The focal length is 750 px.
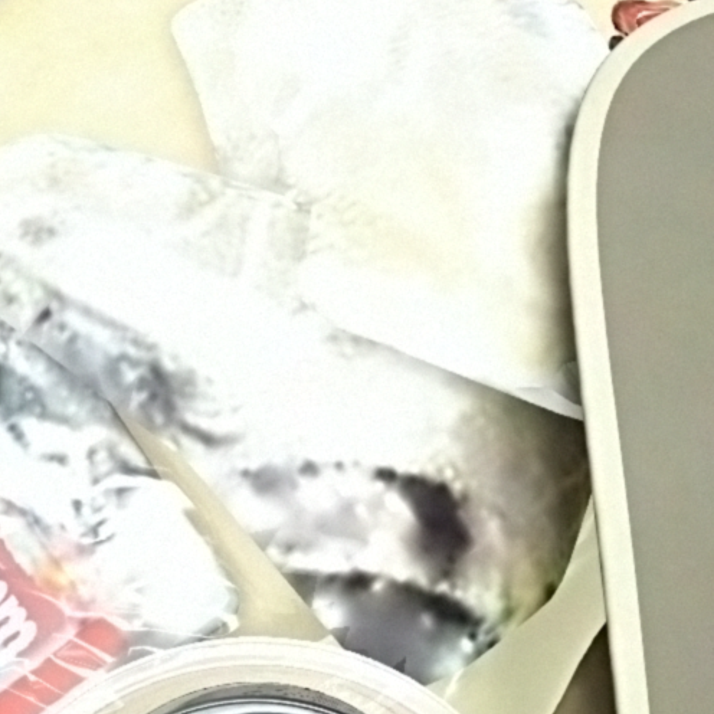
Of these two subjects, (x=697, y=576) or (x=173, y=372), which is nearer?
(x=697, y=576)

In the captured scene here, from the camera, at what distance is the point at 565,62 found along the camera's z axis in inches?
7.38

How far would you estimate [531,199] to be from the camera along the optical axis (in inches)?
7.19

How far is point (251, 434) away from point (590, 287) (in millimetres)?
87

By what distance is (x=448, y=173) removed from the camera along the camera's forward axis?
19.8 centimetres

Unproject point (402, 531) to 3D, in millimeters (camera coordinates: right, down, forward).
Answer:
(12, 42, 179)

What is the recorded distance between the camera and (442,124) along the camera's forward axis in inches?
7.87

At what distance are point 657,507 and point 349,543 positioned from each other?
75 mm

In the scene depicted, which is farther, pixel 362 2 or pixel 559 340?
pixel 362 2

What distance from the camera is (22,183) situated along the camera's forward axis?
191 mm

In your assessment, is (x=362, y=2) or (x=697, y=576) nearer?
(x=697, y=576)

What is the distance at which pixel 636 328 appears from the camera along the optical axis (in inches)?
5.65

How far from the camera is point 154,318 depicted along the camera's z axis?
0.189 metres

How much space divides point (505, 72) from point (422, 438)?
0.100 meters

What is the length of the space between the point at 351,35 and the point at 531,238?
0.105 metres

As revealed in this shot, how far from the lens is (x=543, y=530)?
0.191 m

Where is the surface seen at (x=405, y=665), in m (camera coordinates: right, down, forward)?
(0.013, 0.076, 0.175)
